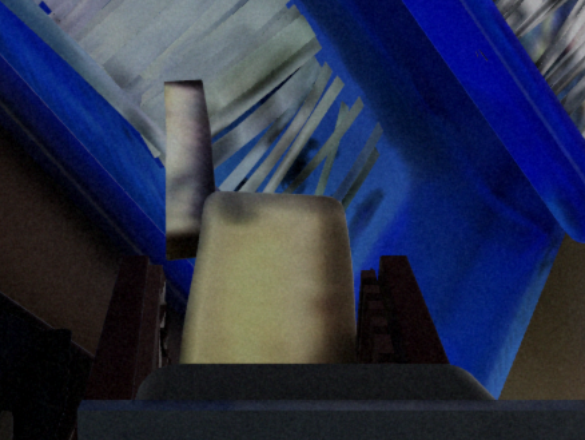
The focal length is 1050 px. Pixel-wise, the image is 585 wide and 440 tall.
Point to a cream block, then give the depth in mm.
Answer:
(262, 288), 172 mm

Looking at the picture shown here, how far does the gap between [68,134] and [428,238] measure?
201 millimetres

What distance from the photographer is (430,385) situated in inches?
2.59

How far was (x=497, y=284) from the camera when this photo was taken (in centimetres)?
44.9

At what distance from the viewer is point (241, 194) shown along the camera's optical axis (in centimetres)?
20.1

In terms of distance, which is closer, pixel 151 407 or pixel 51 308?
pixel 151 407

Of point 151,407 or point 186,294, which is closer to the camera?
point 151,407

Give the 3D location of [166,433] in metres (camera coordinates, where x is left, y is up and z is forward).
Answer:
(0.007, -0.011, 0.054)

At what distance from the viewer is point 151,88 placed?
0.346 meters

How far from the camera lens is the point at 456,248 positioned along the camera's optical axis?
1.531 feet

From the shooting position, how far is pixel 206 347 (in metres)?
0.157

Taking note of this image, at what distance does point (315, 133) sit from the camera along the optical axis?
1.377 ft

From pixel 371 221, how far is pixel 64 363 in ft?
0.593

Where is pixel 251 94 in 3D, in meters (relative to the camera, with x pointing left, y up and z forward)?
(0.015, 0.045, 0.376)

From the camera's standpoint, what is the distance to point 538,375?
1.627ft

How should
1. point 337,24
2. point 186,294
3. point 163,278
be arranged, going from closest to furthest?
point 163,278, point 186,294, point 337,24

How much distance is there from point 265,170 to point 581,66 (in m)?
0.138
